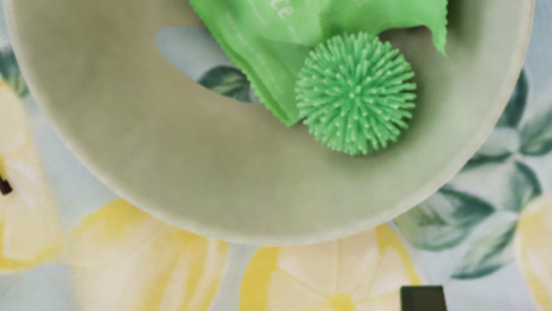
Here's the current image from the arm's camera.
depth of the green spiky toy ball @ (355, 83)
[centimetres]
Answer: 30.8 centimetres.
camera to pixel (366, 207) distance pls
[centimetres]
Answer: 30.3 centimetres.
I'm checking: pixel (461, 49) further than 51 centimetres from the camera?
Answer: No.
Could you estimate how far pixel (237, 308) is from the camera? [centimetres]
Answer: 38.3 centimetres.
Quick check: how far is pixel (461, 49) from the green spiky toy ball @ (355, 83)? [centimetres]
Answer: 3.6 centimetres.
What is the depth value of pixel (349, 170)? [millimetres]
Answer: 323 millimetres.
